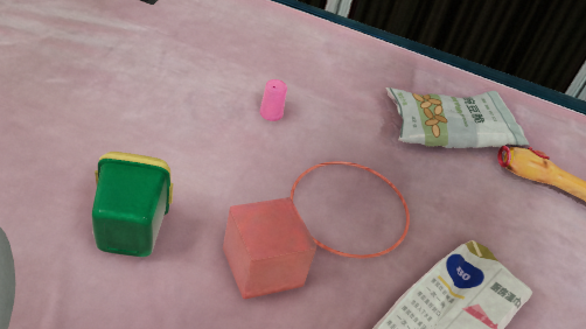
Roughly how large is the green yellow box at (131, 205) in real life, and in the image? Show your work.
True span ≈ 10.4 cm
Edge pixels: (128, 255), (136, 154)
Span in the image = √((136 − 128)² + (255 − 154)²) = 101 px
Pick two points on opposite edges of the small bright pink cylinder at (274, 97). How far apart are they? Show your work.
True span ≈ 5.3 cm
Edge pixels: (269, 120), (278, 79)
Span in the image = √((278 − 269)² + (120 − 79)²) = 42 px
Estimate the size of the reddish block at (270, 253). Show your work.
True span ≈ 9.5 cm
Edge pixels: (259, 201), (279, 291)
Span in the image = √((279 − 259)² + (291 − 201)²) = 92 px
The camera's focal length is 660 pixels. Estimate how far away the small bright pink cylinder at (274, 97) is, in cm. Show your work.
Depth = focal length × true span / span in the image = 660 × 5.3 / 42 = 83.3 cm
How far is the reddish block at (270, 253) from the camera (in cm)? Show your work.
Depth = focal length × true span / span in the image = 660 × 9.5 / 92 = 68.2 cm
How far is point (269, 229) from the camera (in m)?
0.64
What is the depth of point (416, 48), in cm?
103.7
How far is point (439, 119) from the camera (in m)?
0.88
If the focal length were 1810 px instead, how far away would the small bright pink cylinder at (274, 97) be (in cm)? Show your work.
Depth = focal length × true span / span in the image = 1810 × 5.3 / 42 = 228.4 cm
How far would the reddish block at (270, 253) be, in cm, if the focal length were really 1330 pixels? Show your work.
Depth = focal length × true span / span in the image = 1330 × 9.5 / 92 = 137.3 cm
